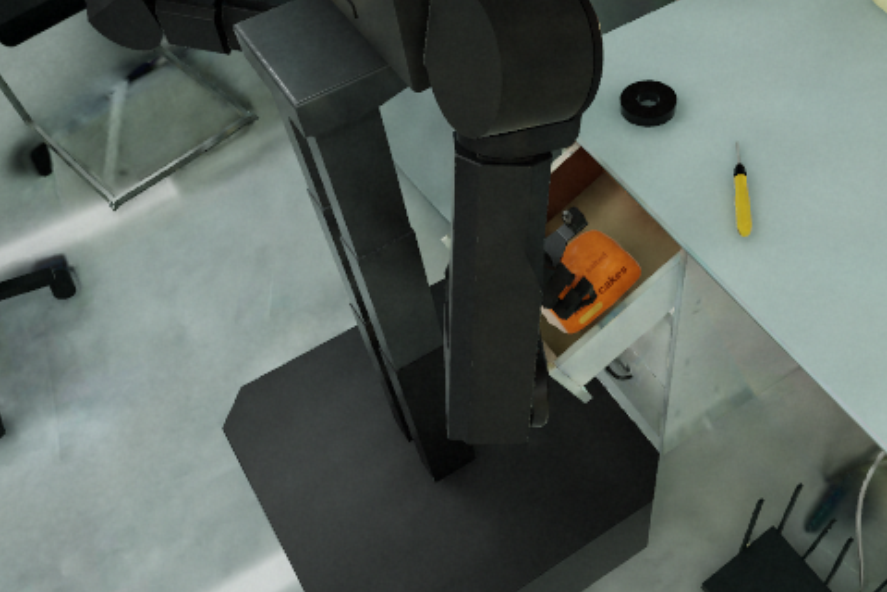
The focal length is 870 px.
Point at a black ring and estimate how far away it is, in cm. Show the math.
Location: (666, 100)
Edge pixels: (619, 103), (675, 103)
Size in the image = 675 - 619 = 56 px
Physical size ≈ 8.0 cm
Distance = focal length × physical size / size in the image = 870 × 8.0 / 56 = 124.3 cm
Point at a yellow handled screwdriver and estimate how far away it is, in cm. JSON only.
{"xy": [743, 230], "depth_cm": 110.0}
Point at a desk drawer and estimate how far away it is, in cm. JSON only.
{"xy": [647, 396], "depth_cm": 164.5}
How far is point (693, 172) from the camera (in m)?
1.181
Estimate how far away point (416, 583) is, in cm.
137.2
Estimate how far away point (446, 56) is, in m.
0.723
